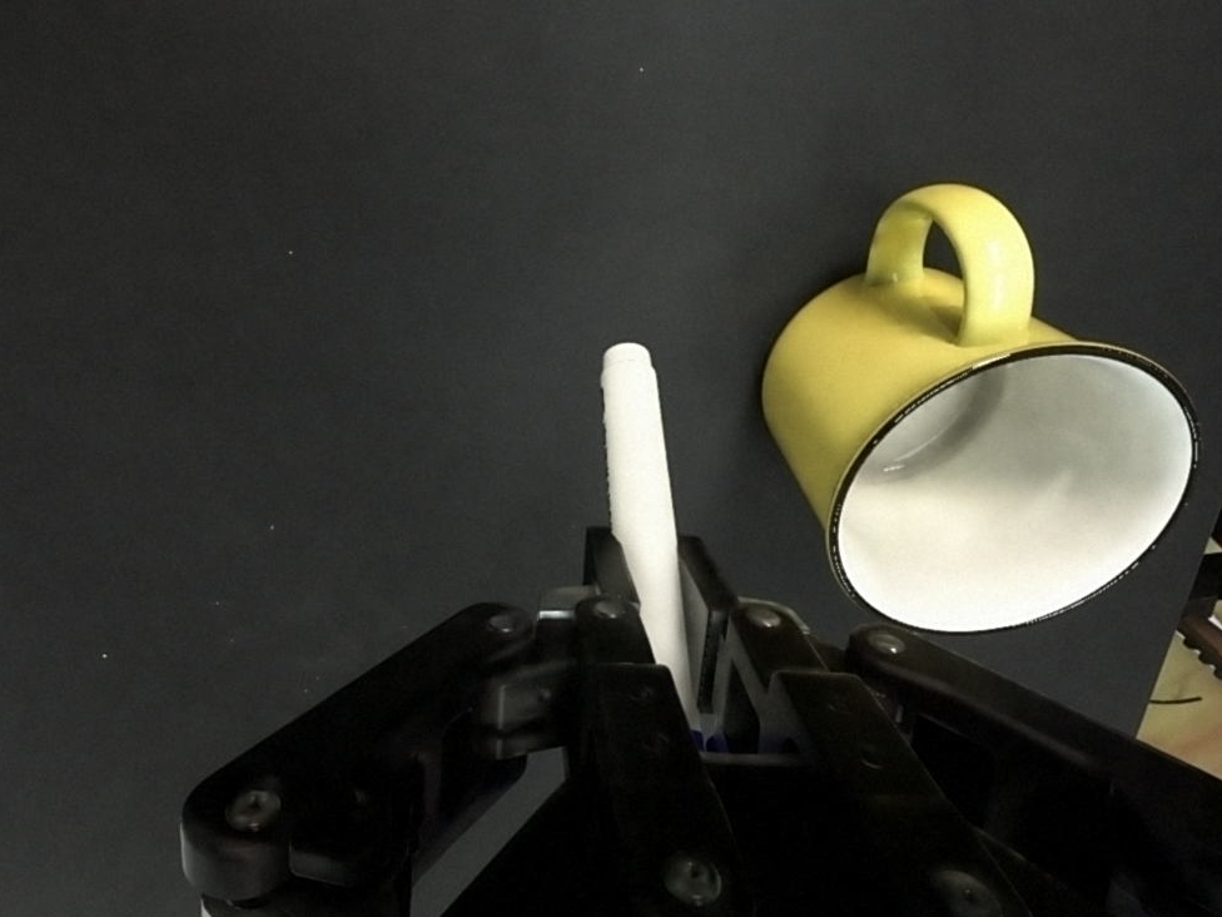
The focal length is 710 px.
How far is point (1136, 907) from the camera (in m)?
0.08
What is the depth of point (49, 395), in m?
0.27
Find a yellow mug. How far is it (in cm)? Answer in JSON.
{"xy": [918, 487], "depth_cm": 26.5}
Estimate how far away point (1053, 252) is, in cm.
25.0
